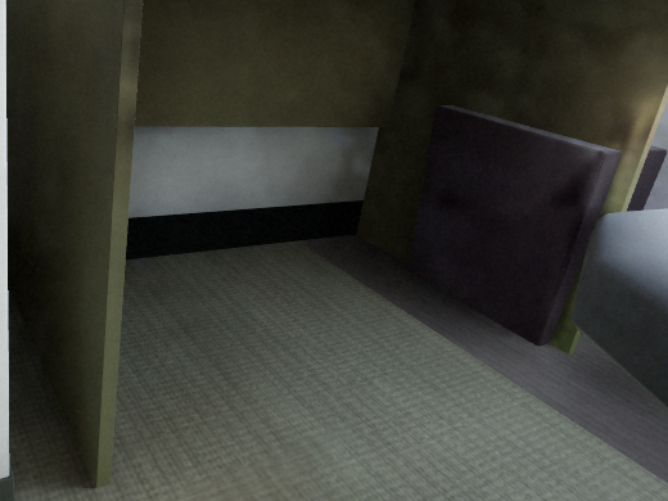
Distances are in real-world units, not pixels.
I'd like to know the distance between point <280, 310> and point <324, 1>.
Roughly 74 centimeters.
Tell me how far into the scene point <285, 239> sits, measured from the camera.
Roughly 169 centimeters.
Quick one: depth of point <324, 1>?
Roughly 141 centimeters.
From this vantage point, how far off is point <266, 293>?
Roughly 138 centimeters.
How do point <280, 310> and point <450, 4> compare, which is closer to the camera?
Point <280, 310>.
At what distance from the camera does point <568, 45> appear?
Roughly 132 centimeters.
